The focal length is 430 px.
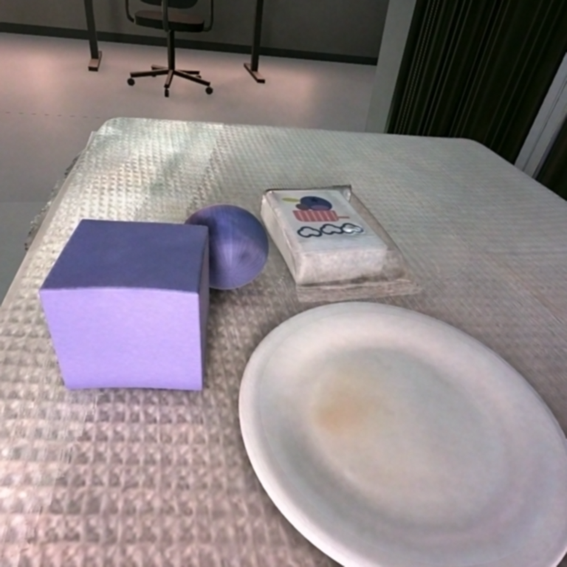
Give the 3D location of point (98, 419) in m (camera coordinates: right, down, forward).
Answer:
(-0.093, 0.068, 0.216)

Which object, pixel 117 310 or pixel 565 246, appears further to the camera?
pixel 565 246

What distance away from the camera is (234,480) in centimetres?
20.0

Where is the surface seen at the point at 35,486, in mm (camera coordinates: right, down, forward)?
(-107, 88, 187)

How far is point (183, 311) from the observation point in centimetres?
20.3

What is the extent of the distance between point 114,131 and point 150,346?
41.0cm

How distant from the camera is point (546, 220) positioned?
0.484 m

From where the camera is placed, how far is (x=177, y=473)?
0.656 feet

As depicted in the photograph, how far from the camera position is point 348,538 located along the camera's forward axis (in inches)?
6.81

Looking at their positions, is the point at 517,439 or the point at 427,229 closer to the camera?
the point at 517,439

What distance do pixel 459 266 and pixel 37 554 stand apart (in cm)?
35.0

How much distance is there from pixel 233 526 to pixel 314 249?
189 millimetres

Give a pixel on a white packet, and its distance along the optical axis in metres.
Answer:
(363, 265), 0.317 metres

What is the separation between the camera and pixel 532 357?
11.65 inches

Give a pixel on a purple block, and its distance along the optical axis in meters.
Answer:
(141, 291), 0.194 meters

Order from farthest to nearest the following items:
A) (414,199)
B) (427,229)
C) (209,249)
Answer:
(414,199), (427,229), (209,249)

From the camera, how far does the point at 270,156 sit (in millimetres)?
531

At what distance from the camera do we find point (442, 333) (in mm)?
286

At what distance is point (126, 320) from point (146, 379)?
4.4 cm
